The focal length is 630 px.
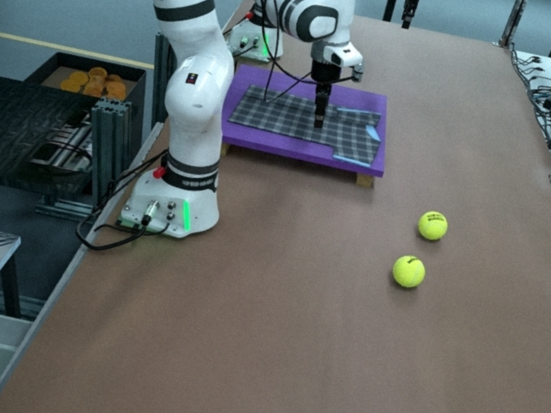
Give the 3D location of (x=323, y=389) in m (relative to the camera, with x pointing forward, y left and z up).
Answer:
(1.128, -0.086, -0.329)

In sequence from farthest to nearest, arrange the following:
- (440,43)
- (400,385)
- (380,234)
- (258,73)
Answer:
(440,43)
(258,73)
(380,234)
(400,385)

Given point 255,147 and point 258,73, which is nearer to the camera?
point 255,147

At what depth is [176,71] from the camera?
119.8 cm

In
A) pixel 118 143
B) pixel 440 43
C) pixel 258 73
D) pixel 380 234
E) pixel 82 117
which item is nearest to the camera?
pixel 380 234

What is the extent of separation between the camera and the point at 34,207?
101.96 inches

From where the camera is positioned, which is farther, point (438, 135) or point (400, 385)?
point (438, 135)

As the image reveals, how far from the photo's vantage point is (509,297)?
142.0cm

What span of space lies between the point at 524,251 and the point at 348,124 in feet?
1.936

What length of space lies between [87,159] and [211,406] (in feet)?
3.651

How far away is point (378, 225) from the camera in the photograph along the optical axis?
156.3 cm

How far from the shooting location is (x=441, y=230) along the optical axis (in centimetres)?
151.2

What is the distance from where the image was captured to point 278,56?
7.634ft

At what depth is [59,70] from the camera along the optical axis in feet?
9.279

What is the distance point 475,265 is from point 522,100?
112.3cm

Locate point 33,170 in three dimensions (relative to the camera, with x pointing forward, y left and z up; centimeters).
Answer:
(185.4, 71.5, 10.5)

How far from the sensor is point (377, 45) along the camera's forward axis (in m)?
2.596

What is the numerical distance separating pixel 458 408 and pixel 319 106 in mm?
775

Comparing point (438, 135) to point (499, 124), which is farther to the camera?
point (499, 124)

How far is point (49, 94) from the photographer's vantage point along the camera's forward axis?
2.231m

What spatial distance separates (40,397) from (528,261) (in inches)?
45.04

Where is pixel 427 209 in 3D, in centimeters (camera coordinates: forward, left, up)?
(165.8, -40.2, -0.8)

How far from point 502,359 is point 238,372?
53.9cm
